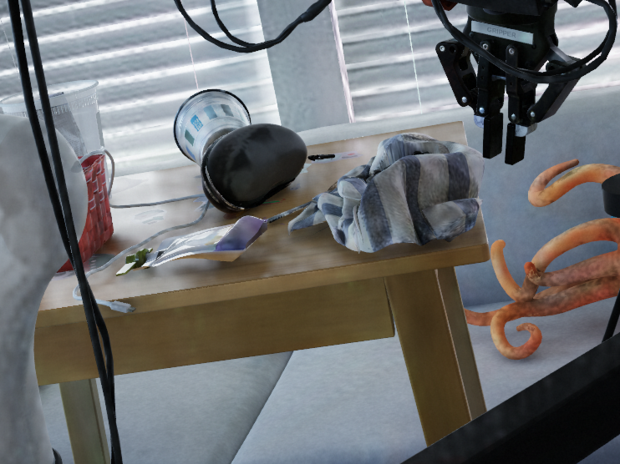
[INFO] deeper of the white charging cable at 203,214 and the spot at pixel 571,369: the white charging cable at 203,214
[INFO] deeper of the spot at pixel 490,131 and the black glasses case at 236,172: the black glasses case at 236,172
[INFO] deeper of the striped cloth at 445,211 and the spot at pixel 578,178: the spot at pixel 578,178
